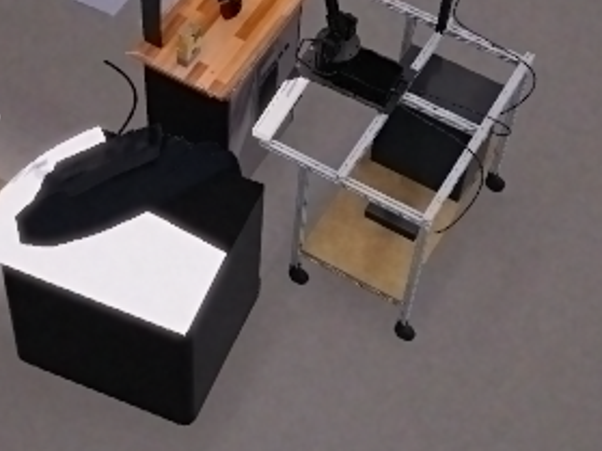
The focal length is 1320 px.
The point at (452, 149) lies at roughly 3.15 m from the camera.
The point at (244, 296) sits 3.16 m from the camera.
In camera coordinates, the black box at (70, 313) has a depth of 2.86 m.
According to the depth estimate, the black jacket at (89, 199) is 2.83 m from the camera.
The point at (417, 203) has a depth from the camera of 3.30 m.
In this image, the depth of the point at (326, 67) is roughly 2.96 m.
